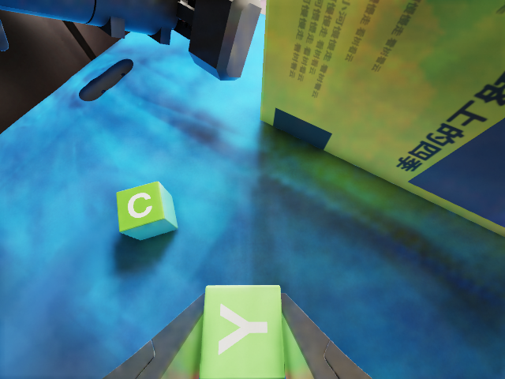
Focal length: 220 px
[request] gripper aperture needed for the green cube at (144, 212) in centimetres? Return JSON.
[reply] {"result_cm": 4.0}
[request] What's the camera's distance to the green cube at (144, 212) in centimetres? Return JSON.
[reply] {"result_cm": 14.6}
